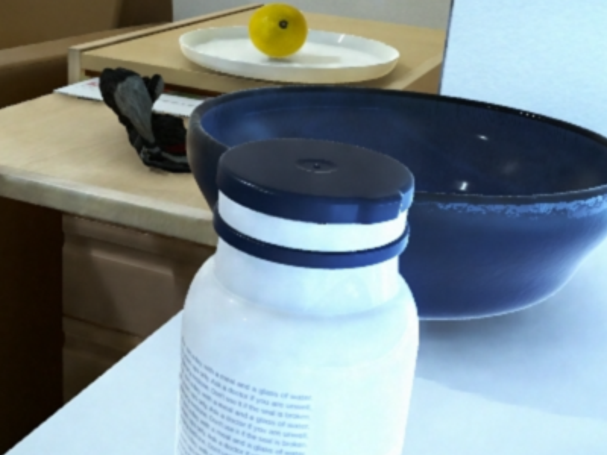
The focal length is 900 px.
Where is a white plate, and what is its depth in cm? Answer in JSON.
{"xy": [217, 43], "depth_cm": 113.8}
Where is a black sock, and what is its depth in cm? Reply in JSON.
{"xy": [134, 94], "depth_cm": 76.0}
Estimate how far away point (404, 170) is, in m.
0.18
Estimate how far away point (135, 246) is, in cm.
108.4
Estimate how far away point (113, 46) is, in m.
1.11
